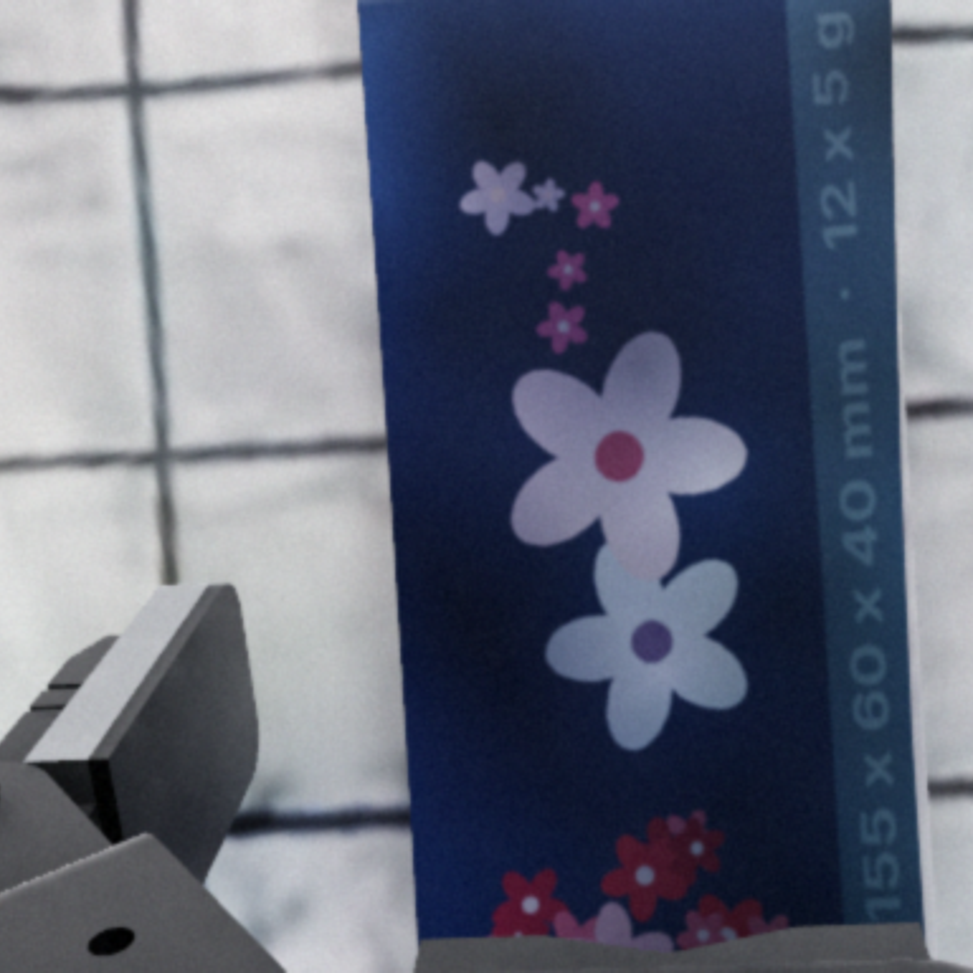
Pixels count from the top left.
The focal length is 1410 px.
how far from the surface at [411, 41] are the gripper tips right now
[1] 14.2 centimeters
[2] 3.0 centimeters
[3] 6.5 centimeters
[4] 1.4 centimeters

3

Is the surface at [394, 153] sitting left or right of the fingertips?
[1] right
[2] left

2

Please estimate how far the surface at [394, 153] lies ahead of the gripper tips along its pointing axis. Measure in cm.

0.6 centimeters

If the hand keeps moving straight where it points, how far until the fingertips are level with the surface at [584, 1] (cm)?

1.2 centimeters

In the tool frame, where vertically is the surface at [584, 1] compared with the gripper's line of pointing?
[1] down by 6.3 centimeters
[2] up by 6.3 centimeters

2

In the tool frame, where vertically is the surface at [394, 153] compared with the gripper's line of pointing?
[1] down by 4.9 centimeters
[2] up by 4.9 centimeters

2

